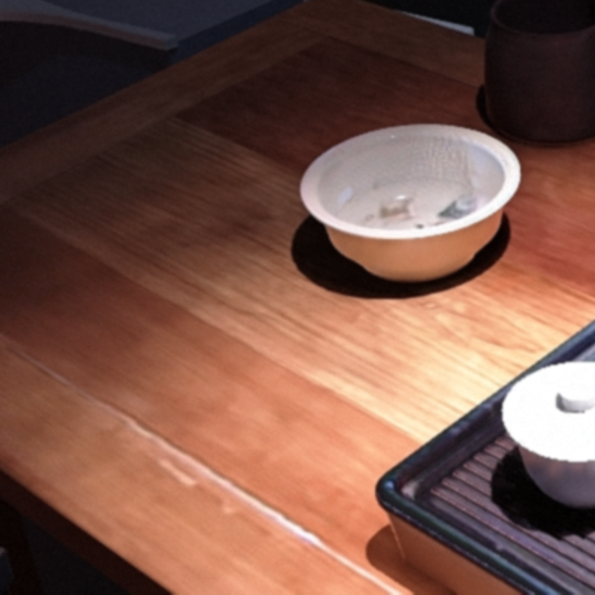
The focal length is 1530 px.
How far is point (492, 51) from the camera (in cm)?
133.1
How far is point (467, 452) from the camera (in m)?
0.934
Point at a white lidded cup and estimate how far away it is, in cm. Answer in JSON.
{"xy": [571, 482], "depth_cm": 85.2}
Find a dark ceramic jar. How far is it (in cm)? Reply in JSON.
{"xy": [544, 41], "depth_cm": 129.6}
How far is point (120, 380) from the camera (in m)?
1.101
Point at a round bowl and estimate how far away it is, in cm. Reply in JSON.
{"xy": [380, 193], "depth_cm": 125.3}
